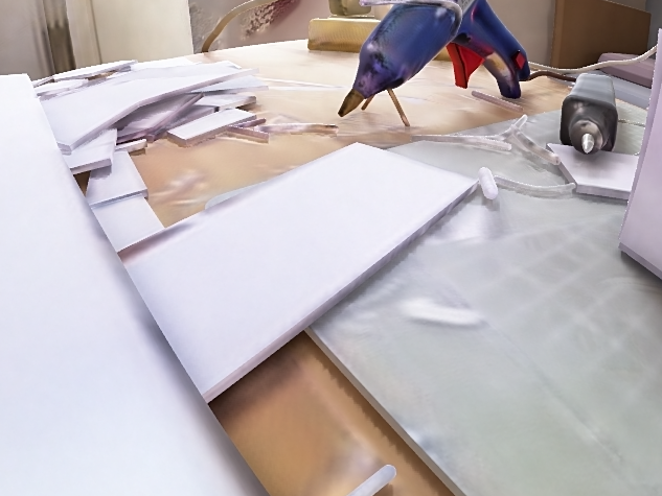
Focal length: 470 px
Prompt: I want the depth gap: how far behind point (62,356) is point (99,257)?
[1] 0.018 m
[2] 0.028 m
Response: 2

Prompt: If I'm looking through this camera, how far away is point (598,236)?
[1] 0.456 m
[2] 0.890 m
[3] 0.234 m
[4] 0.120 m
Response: 4

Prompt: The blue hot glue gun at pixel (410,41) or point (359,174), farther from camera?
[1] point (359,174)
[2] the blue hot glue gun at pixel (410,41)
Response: 2

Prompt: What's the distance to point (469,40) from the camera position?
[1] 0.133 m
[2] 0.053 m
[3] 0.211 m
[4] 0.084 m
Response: 3

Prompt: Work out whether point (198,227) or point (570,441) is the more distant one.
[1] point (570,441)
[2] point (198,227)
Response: 2

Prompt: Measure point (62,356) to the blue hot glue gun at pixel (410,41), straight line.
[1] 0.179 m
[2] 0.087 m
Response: 1

